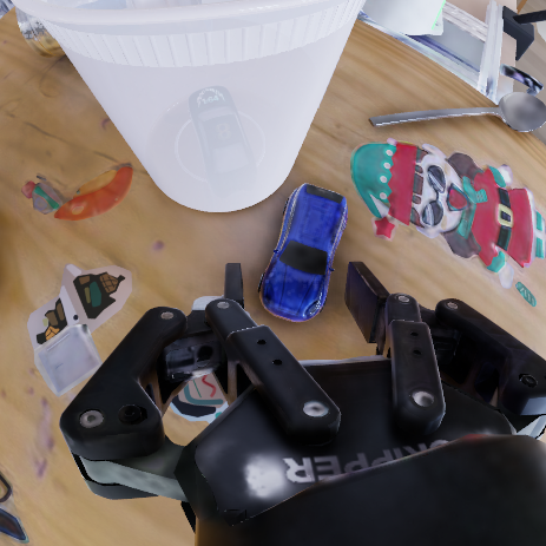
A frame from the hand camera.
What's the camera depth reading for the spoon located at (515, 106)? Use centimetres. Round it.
23 centimeters
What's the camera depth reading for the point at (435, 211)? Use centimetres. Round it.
20 centimeters
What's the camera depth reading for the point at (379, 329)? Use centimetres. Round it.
14 centimeters
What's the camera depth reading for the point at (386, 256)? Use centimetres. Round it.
20 centimeters
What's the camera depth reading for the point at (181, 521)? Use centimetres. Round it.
15 centimeters
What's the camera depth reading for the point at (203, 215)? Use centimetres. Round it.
19 centimeters
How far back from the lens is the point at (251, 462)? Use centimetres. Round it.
7 centimeters
